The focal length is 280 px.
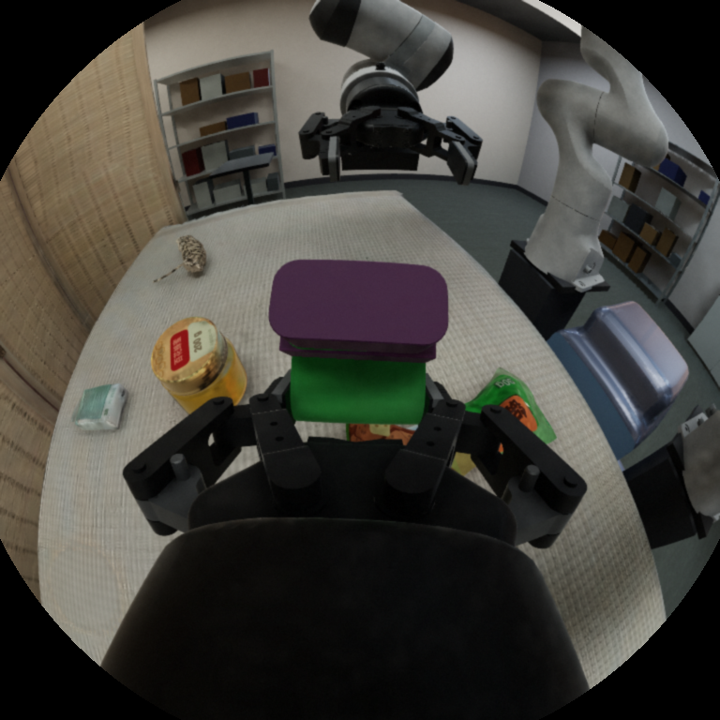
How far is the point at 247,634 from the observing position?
0.042 ft

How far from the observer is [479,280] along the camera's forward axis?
15.71 inches

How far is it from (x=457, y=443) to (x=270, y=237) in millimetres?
528

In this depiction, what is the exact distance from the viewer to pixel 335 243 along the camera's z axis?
1.559ft

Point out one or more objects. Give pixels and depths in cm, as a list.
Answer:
- grey flat-topped furniture [251,164]: 103.1 cm
- purple brick [400,319]: 8.8 cm

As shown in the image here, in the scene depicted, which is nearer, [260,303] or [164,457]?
[164,457]

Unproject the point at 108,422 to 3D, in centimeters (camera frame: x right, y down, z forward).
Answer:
(-28.1, 7.0, 21.3)

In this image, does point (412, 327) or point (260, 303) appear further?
point (260, 303)

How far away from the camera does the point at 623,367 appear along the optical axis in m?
0.315

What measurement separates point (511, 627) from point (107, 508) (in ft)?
1.133

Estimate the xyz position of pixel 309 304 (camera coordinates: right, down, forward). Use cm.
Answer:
(-1.6, -1.8, 8.8)

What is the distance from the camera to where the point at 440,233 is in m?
0.511

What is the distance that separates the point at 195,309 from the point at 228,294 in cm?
5.6

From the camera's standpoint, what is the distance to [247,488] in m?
0.061

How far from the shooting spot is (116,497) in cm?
18.3

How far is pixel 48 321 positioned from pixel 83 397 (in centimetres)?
49.0

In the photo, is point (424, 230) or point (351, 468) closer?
point (351, 468)

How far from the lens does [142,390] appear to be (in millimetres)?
268
